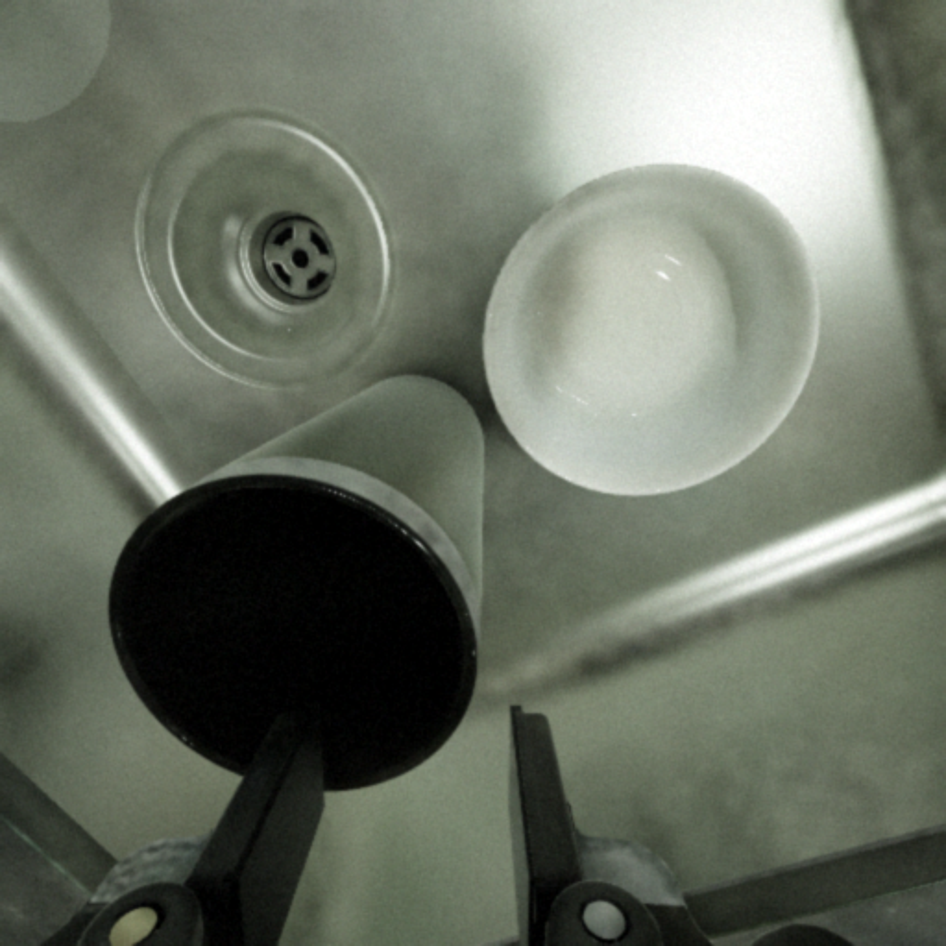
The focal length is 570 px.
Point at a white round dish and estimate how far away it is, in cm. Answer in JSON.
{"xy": [701, 346], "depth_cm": 24.8}
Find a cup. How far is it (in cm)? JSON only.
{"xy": [340, 533], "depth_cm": 24.2}
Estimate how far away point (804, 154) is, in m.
0.22
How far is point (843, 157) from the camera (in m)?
0.22
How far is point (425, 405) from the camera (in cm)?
21.2
